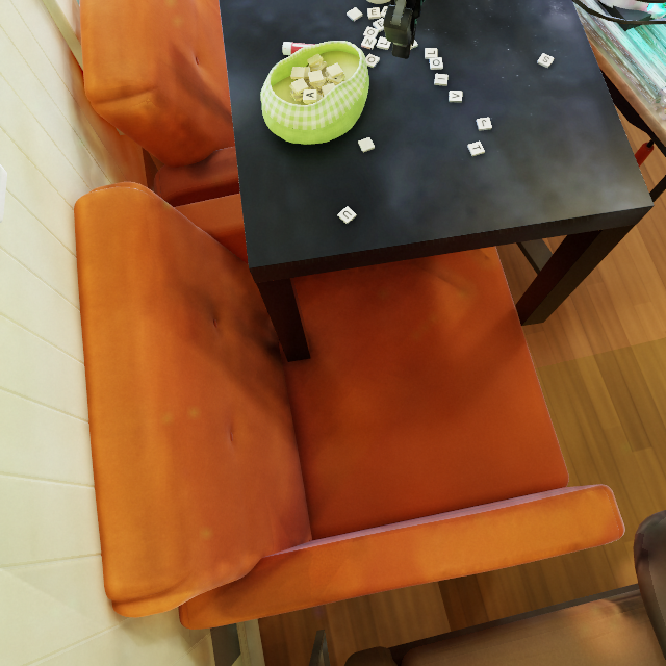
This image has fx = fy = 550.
depth from camera for the green container at column 281, row 110
[inches]
approximately 29.2 inches
Could you check if the surface at column 108, row 580 is closer to the camera than 56 inches?
yes
Please estimate how far the green container at column 281, row 110 lies from the surface at column 614, row 471. [inches]
approximately 51.7 inches
How far back is the surface at column 610, row 210 relative to the surface at column 46, row 491, as seen by the camera, in inches?
approximately 6.5 inches
Which is closer to where the photo was taken from, the surface at column 110, row 376 or the surface at column 35, row 516?
the surface at column 35, row 516
Work out how far the surface at column 614, row 471 is from the camera's viewpoint. [inches]
approximately 59.1 inches
Q: distance between the surface at column 46, row 491 and the surface at column 108, row 580, in inches?
approximately 6.1 inches
